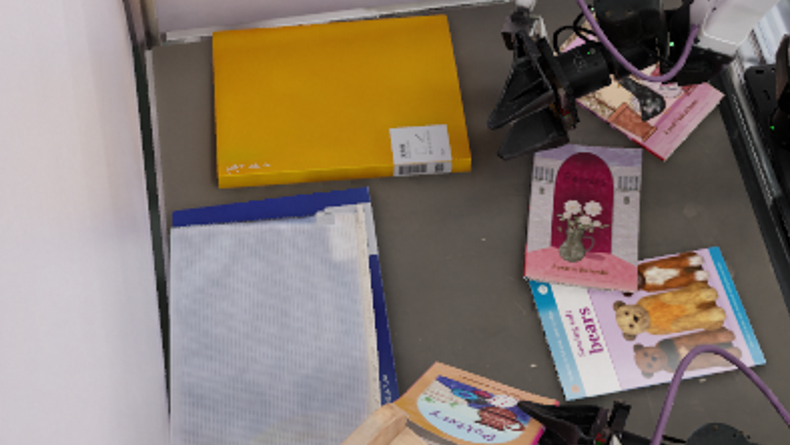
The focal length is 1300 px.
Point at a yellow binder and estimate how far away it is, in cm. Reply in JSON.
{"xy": [315, 73], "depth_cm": 167.9}
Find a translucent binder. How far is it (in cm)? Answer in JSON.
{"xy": [265, 413], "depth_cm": 145.7}
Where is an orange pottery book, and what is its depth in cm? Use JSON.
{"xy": [484, 429], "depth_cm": 121.2}
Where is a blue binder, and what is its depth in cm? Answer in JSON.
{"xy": [203, 217], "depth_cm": 159.1}
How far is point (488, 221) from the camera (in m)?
1.573
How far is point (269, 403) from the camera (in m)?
1.462
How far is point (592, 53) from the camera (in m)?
1.483
